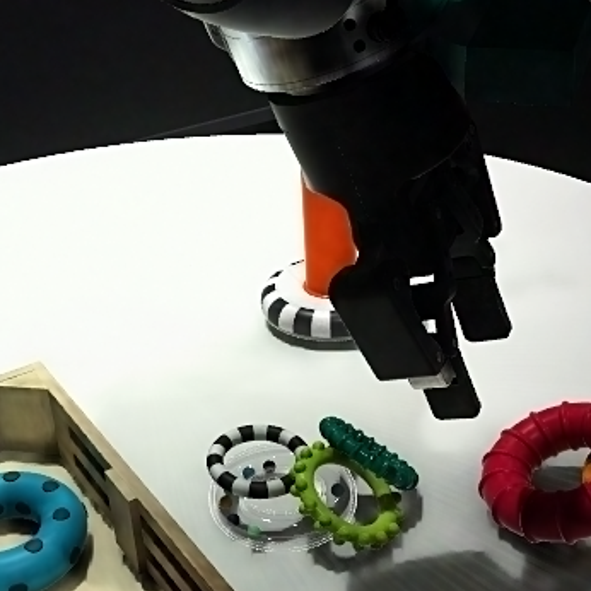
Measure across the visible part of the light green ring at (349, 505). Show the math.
True span ≈ 6.6 cm
Edges: (294, 466), (394, 537)
Span in pixels = √((394 - 294)² + (537 - 466)²) = 123 px
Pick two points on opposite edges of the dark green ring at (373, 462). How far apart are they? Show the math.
True span ≈ 6.4 cm
Edges: (321, 421), (416, 486)
Span in pixels = √((416 - 321)² + (486 - 421)²) = 115 px
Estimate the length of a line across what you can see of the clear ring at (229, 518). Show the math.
True span ≈ 6.5 cm
Edges: (210, 506), (320, 544)
Span in pixels = √((320 - 210)² + (544 - 506)²) = 116 px
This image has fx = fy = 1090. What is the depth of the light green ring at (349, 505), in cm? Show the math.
Distance from the camera = focal length · true span / span in pixels = 1090 · 6.6 / 123 = 58.5 cm
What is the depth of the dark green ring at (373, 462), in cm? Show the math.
Distance from the camera = focal length · true span / span in pixels = 1090 · 6.4 / 115 = 60.7 cm
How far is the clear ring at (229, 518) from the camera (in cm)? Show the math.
Distance from the camera = focal length · true span / span in pixels = 1090 · 6.5 / 116 = 61.1 cm
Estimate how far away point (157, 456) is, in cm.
68.8
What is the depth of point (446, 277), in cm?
46.6
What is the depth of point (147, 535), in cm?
57.4
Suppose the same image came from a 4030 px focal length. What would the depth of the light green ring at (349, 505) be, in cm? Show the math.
Distance from the camera = focal length · true span / span in pixels = 4030 · 6.6 / 123 = 216.2 cm
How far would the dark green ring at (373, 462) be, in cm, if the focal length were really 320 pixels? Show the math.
Distance from the camera = focal length · true span / span in pixels = 320 · 6.4 / 115 = 17.8 cm
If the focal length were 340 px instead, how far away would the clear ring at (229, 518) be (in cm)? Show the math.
Distance from the camera = focal length · true span / span in pixels = 340 · 6.5 / 116 = 19.1 cm
